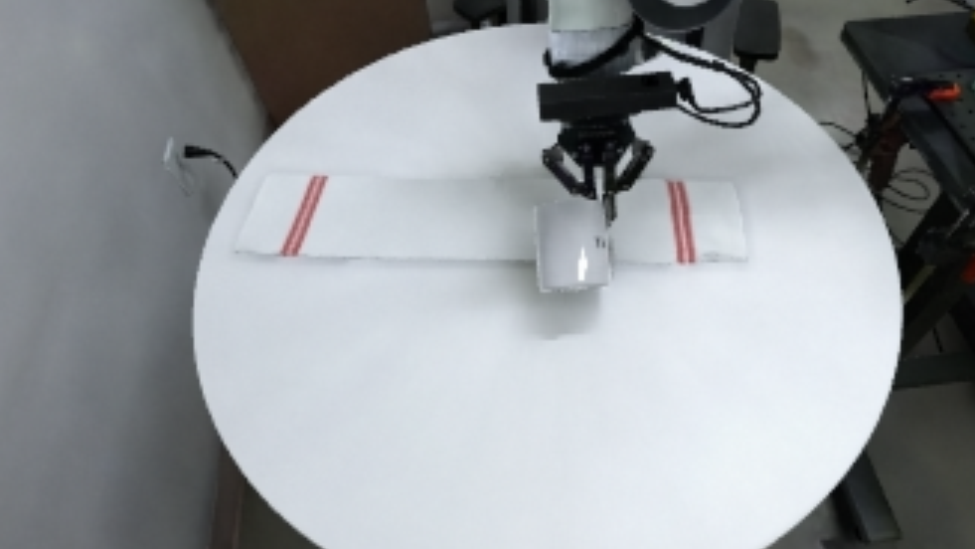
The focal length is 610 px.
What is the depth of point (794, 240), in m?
0.802
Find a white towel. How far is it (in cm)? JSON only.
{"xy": [430, 204], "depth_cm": 84.3}
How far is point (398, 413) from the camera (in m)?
0.654
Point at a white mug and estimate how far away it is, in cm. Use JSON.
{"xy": [585, 252], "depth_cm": 65.8}
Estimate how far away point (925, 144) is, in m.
0.812
